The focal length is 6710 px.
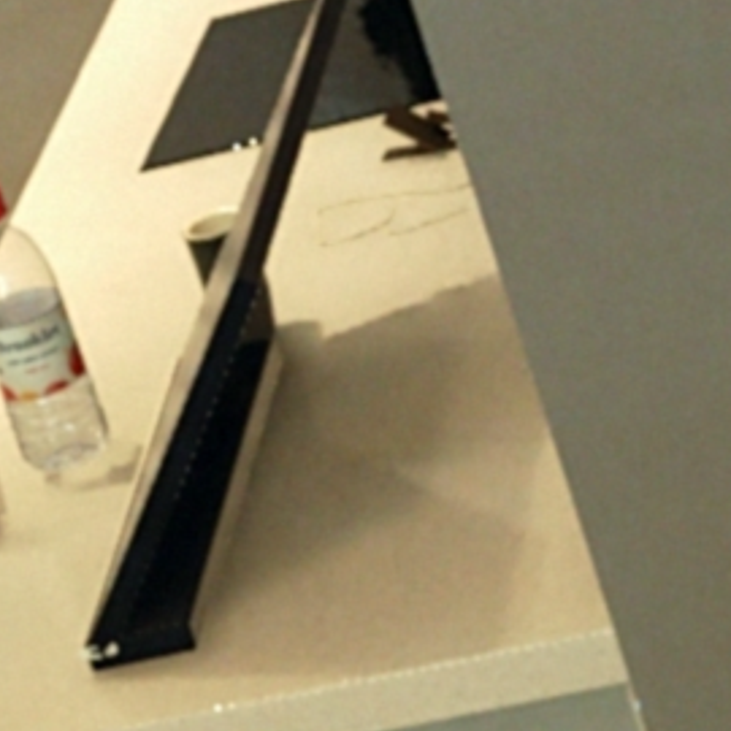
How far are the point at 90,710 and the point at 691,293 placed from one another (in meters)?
0.52

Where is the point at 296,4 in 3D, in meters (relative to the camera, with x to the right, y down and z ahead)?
(-0.055, -0.289, 5.372)

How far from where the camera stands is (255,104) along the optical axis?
518.5cm

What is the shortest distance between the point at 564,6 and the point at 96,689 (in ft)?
2.02

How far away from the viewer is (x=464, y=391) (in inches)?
179.00

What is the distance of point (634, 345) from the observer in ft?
13.17

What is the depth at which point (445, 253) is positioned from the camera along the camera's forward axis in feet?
15.71

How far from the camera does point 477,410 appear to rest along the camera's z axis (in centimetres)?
451.0

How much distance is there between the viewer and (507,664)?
13.630 ft

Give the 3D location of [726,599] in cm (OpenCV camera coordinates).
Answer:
(21.9, 14.2, 407.8)

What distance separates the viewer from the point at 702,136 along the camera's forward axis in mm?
3952

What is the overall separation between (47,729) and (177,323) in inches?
25.02

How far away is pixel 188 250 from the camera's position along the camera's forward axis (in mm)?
4719

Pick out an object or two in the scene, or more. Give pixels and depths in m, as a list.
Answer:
- black screen (158, 572): 4.362 m
- water bottle (55, 431): 4.605 m
